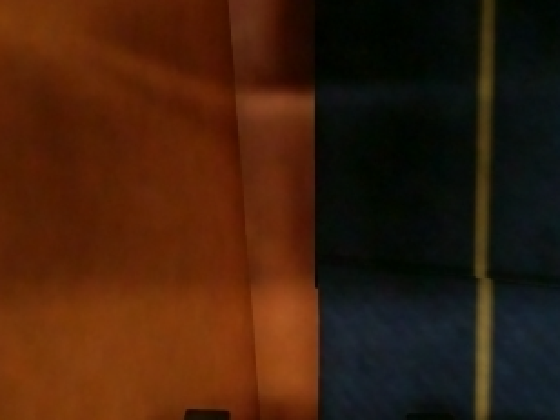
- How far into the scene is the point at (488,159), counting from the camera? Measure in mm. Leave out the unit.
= 152
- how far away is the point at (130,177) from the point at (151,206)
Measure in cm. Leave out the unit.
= 0.7
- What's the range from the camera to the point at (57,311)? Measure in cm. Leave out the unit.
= 13.1
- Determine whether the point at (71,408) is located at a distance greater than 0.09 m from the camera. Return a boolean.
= true
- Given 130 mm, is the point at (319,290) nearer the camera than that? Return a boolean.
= false
